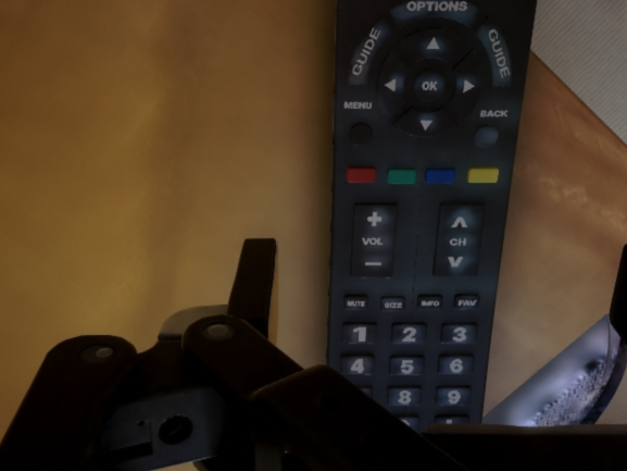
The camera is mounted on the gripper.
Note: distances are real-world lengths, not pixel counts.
Input: I'd like to know the distance between the point at (430, 308) and the point at (8, 69).
Output: 13.5cm
Input: Between the point at (46, 20) and the point at (500, 90), how far is it?
Output: 12.1cm
Input: Find the real distance, not the image one, between the point at (504, 417) and the point at (30, 174).
Output: 60.0cm
Input: How far away from the viewer does the point at (30, 174) sit?
Output: 20.5cm
